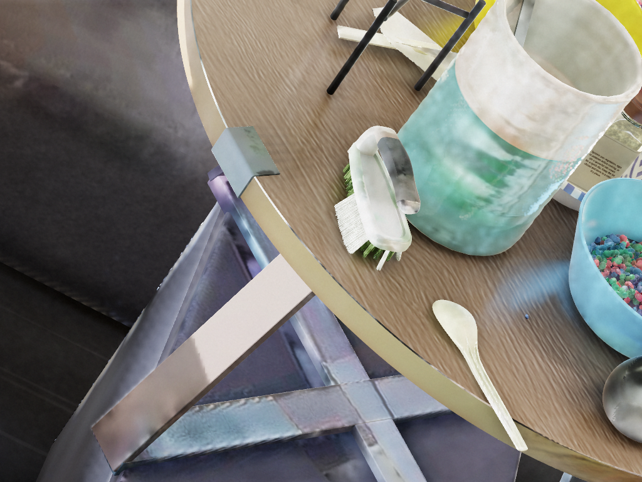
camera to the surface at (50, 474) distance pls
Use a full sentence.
Measured from the camera, the surface at (50, 474) is 2.73 m away.
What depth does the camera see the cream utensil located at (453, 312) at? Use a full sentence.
The cream utensil located at (453, 312) sits 1.83 m from the camera.
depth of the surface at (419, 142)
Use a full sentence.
The depth at the surface at (419, 142) is 1.87 m.
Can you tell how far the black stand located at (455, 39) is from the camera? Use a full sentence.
Measured from the camera, the black stand located at (455, 39) is 1.97 m away.
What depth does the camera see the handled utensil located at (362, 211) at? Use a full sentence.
From the look of it, the handled utensil located at (362, 211) is 1.83 m from the camera.
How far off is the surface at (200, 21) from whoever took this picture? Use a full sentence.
From the viewpoint of this photo, the surface at (200, 21) is 1.93 m away.
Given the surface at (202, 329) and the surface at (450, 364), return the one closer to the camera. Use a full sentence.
From the camera's viewpoint, the closer of the surface at (202, 329) and the surface at (450, 364) is the surface at (450, 364).
